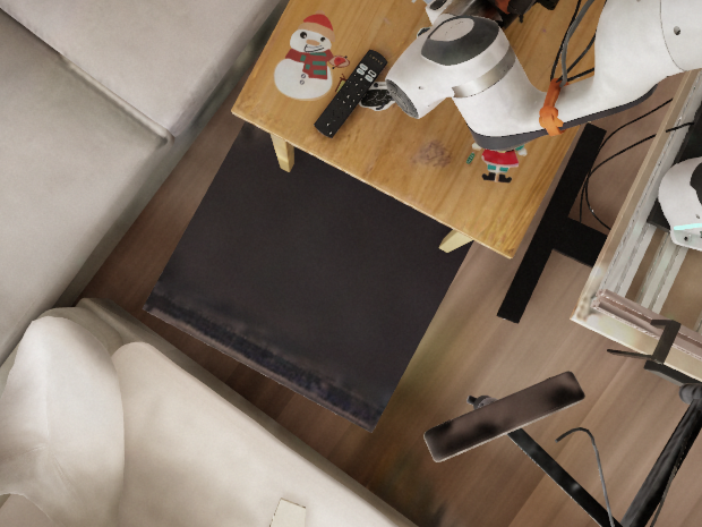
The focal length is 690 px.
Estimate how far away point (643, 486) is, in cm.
87.3
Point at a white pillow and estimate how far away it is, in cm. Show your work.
Position in the image: (41, 421)
Edges: (21, 495), (58, 317)
Size in pixels = sqrt((58 - 21)^2 + (495 - 317)^2) = 182 px
True size: about 35.6 cm
Depth = focal length * true size / size in pixels = 690 * 35.6 / 182 = 135.0 cm
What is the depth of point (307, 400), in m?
2.01
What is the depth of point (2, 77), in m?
1.61
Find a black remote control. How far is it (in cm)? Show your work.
Position in the image: (336, 120)
Edges: (321, 133), (380, 54)
Size in pixels = sqrt((380 - 321)^2 + (133 - 54)^2) = 99 px
True size: about 15.7 cm
Depth = focal length * true size / size in pixels = 690 * 15.7 / 99 = 109.4 cm
